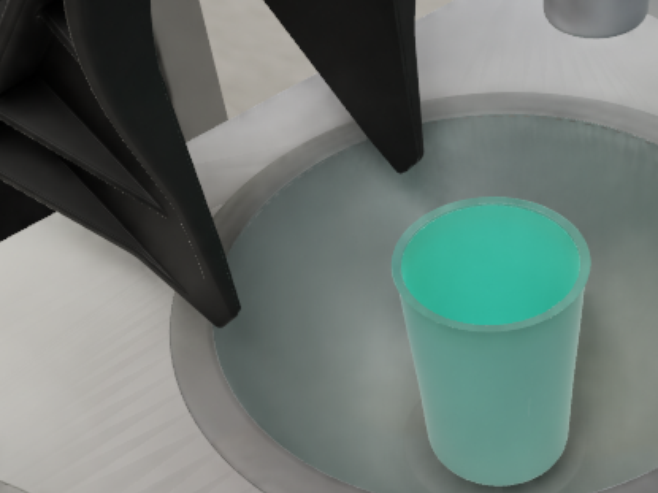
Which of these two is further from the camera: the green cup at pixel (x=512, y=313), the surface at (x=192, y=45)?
The surface at (x=192, y=45)

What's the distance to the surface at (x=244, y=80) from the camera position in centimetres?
128.6 centimetres

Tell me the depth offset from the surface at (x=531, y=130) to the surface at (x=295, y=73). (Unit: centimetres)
92.3 centimetres

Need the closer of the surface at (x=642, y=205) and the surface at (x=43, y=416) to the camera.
The surface at (x=43, y=416)

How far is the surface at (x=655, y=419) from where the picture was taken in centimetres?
33.3 centimetres

